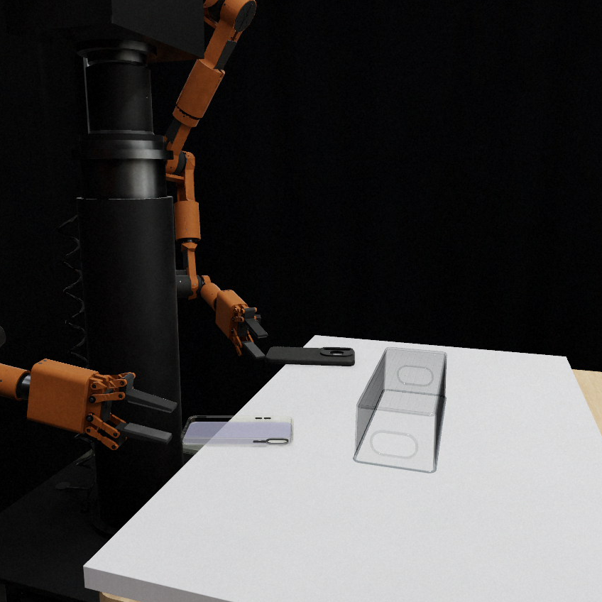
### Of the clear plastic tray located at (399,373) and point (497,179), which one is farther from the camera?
I think point (497,179).

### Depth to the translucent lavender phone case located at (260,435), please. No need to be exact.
I'd estimate 80 cm.

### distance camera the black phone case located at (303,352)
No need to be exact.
It's roughly 113 cm from the lens.

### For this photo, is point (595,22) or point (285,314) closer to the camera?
It's point (595,22).

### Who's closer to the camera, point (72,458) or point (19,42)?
Point (19,42) sits closer.

